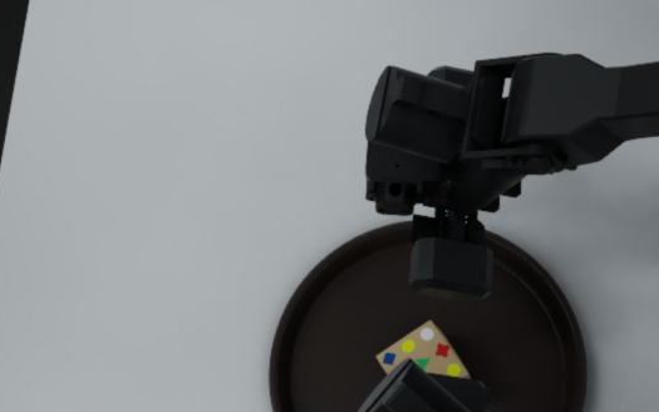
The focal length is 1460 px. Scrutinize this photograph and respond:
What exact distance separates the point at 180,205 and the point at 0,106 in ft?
3.283

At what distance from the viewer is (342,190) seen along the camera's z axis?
4.370 feet

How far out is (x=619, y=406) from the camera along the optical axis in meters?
1.233

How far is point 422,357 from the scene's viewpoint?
47.56 inches

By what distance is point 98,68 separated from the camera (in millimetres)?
1410

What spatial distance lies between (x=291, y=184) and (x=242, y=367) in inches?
6.93

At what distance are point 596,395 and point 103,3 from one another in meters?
0.608

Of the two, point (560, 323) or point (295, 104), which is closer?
point (560, 323)

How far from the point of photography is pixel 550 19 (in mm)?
1359

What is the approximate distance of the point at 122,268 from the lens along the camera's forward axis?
4.387 ft

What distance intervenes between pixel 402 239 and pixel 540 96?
1.124ft

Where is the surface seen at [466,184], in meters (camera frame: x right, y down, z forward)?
(0.103, -0.016, 1.094)

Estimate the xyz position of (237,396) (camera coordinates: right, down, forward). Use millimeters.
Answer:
(-81, 167, 1282)

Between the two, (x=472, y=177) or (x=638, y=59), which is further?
(x=638, y=59)

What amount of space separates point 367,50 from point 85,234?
1.033ft

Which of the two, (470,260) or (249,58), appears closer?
(470,260)

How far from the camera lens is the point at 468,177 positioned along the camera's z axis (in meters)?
1.086

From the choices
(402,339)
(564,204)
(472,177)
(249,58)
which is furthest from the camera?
(249,58)

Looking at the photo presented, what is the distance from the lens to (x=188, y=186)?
1.355 metres

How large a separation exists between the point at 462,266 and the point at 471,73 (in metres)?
0.163

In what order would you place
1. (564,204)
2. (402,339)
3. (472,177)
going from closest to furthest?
(472,177)
(402,339)
(564,204)

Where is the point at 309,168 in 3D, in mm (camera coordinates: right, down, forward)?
(-19, -34, 1344)

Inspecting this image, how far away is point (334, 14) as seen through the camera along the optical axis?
1393 millimetres
